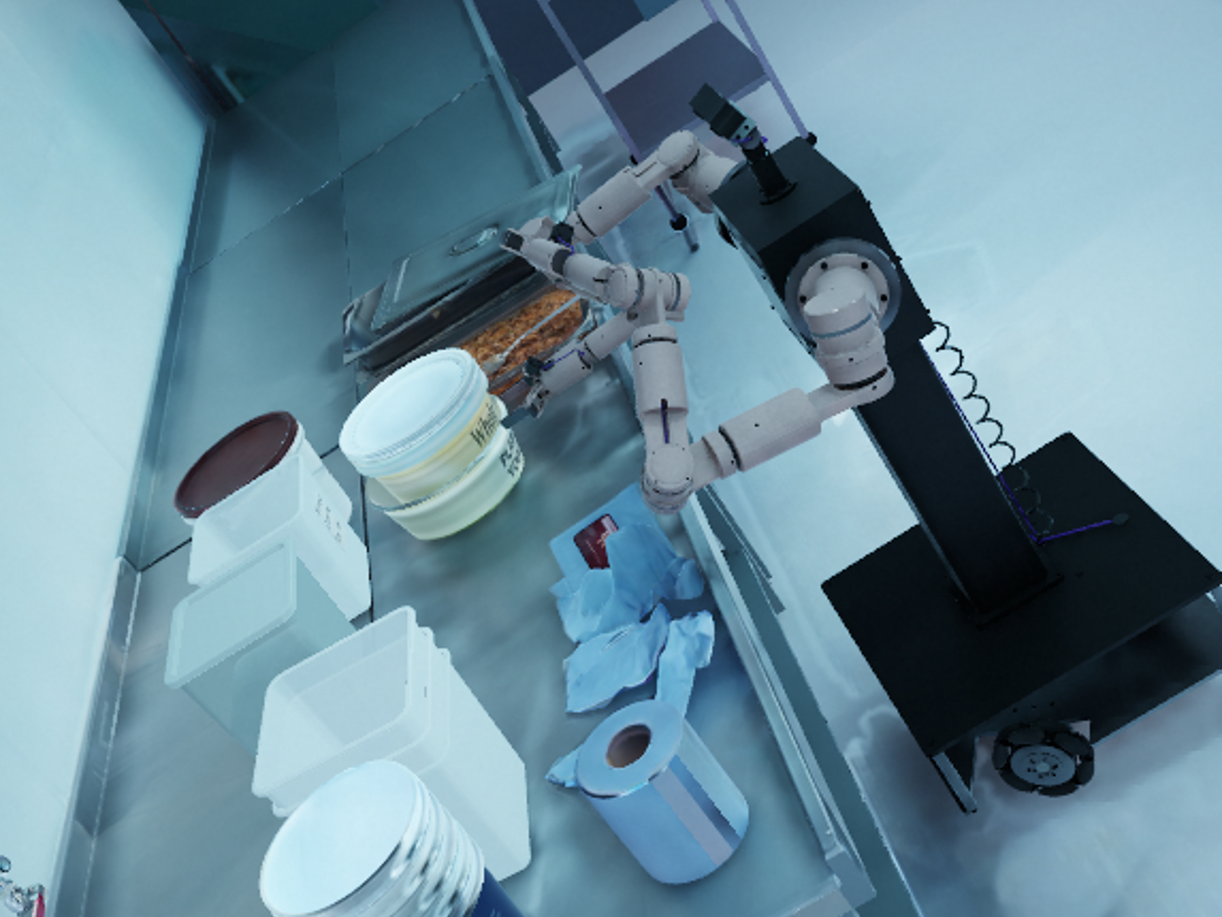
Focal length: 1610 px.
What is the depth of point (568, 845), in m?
2.089
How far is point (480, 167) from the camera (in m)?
4.374
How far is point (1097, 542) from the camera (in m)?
2.851
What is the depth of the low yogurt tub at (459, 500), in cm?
291.8
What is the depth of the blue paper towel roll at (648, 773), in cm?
189.0
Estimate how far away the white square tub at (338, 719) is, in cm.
205.9
